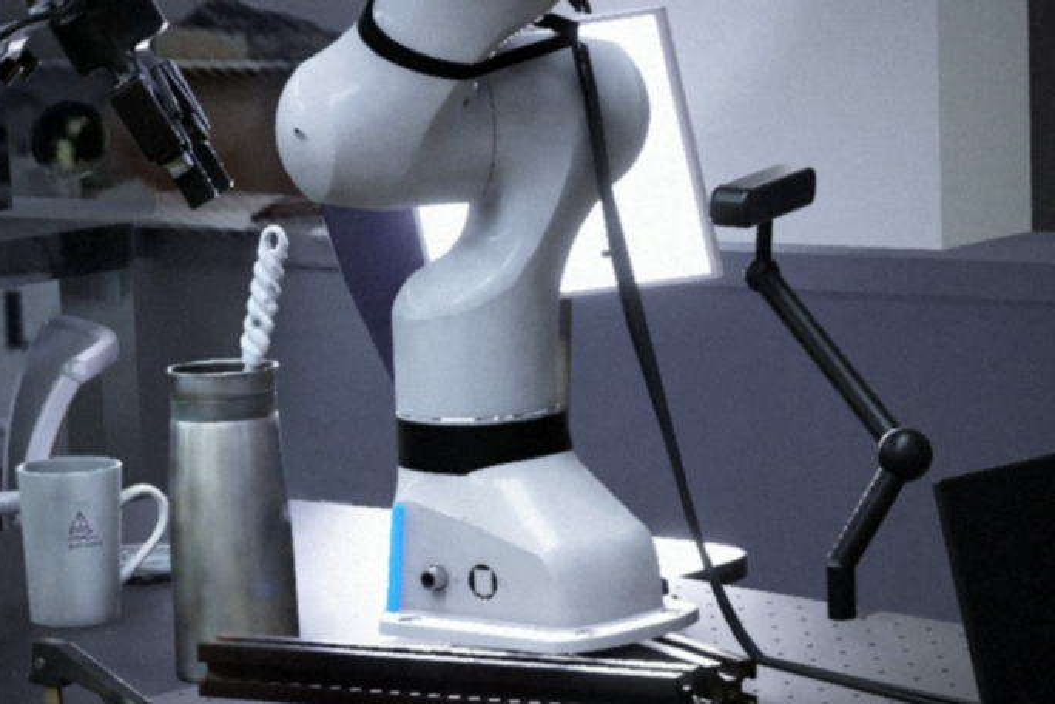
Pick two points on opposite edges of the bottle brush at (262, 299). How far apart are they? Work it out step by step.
Actual size: about 10.9 cm
Edge pixels: (250, 370), (276, 225)
Size in pixels = sqrt((276 - 250)^2 + (370 - 225)^2) = 147 px
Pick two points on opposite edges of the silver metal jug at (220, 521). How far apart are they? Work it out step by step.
Actual size: about 9.1 cm
Edge pixels: (168, 524), (291, 517)
Size in pixels = sqrt((291 - 168)^2 + (524 - 517)^2) = 123 px
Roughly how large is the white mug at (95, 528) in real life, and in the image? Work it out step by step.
Actual size: about 13.9 cm
Edge pixels: (88, 457), (105, 621)
Size in pixels = sqrt((105 - 88)^2 + (621 - 457)^2) = 165 px
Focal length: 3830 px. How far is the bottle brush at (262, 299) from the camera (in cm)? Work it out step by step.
Distance from the camera = focal length * actual size / size in pixels = 3830 * 10.9 / 147 = 284.0 cm
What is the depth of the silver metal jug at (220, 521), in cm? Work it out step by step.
Distance from the camera = focal length * actual size / size in pixels = 3830 * 9.1 / 123 = 283.4 cm
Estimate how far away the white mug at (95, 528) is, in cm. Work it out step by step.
Distance from the camera = focal length * actual size / size in pixels = 3830 * 13.9 / 165 = 322.6 cm
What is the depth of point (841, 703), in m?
2.516
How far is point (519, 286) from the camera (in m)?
2.520
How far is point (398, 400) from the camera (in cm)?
256.5
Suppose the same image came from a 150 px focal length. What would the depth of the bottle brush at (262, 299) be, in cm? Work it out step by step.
Distance from the camera = focal length * actual size / size in pixels = 150 * 10.9 / 147 = 11.1 cm
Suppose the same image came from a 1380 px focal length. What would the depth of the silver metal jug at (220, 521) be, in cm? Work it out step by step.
Distance from the camera = focal length * actual size / size in pixels = 1380 * 9.1 / 123 = 102.1 cm
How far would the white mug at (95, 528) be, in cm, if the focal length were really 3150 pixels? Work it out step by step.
Distance from the camera = focal length * actual size / size in pixels = 3150 * 13.9 / 165 = 265.4 cm
